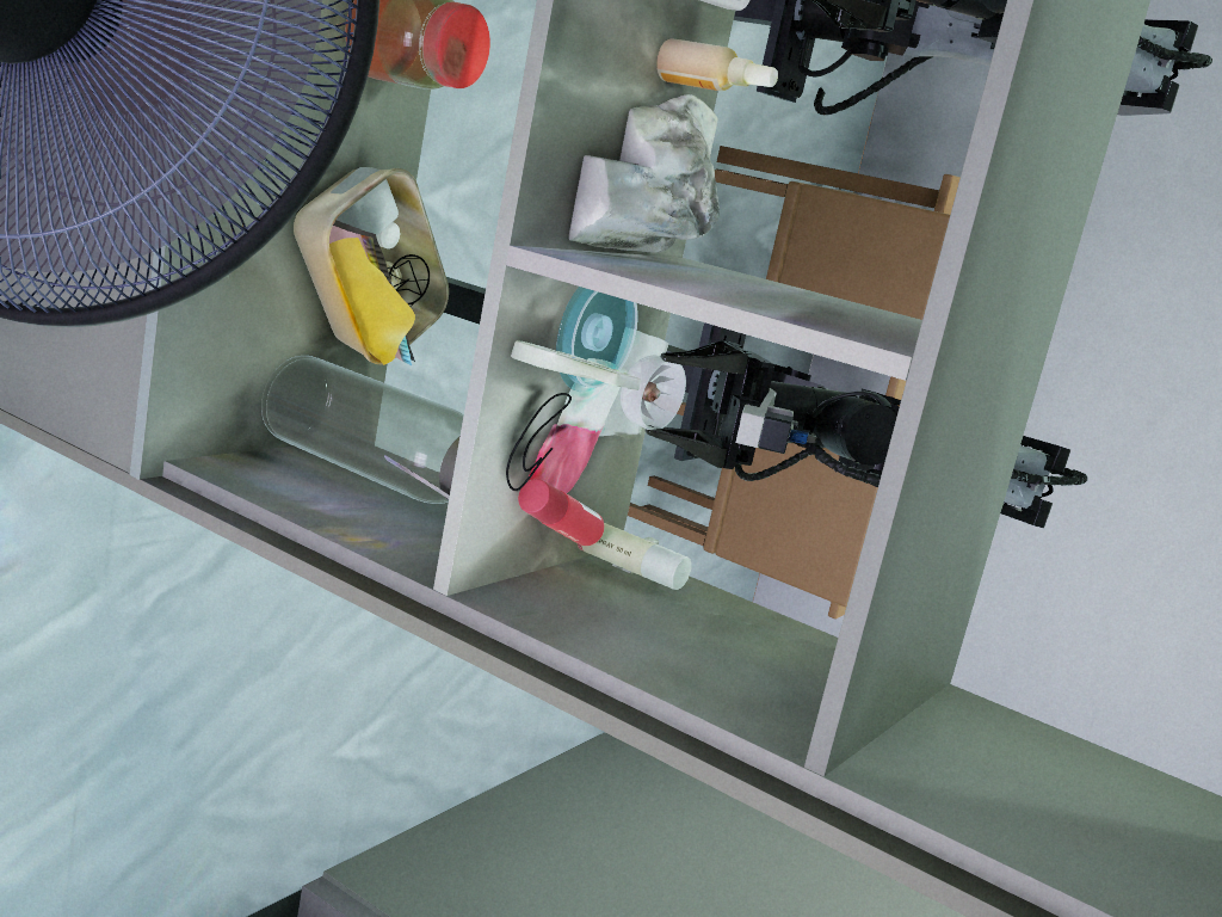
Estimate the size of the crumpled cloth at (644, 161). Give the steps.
Real size ≈ 13.1 cm
Endpoints: (644, 105), (644, 251)
Apparent size = 251 − 105 = 146 px
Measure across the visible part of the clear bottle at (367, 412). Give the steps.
Real size ≈ 10.2 cm
Endpoints: (347, 469), (380, 380)
Apparent size = √((380 − 347)² + (469 − 380)²) = 95 px
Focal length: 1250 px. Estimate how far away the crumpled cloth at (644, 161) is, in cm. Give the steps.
Distance from the camera = focal length × real size / apparent size = 1250 × 13.1 / 146 = 112.2 cm
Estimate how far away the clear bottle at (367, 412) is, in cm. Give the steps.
Distance from the camera = focal length × real size / apparent size = 1250 × 10.2 / 95 = 134.2 cm
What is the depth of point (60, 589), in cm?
233.0
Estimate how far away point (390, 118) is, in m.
1.43
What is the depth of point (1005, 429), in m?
1.04
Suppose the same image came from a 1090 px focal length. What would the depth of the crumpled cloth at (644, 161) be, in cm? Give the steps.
Distance from the camera = focal length × real size / apparent size = 1090 × 13.1 / 146 = 97.8 cm
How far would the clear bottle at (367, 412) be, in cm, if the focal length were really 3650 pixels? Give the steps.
Distance from the camera = focal length × real size / apparent size = 3650 × 10.2 / 95 = 391.9 cm
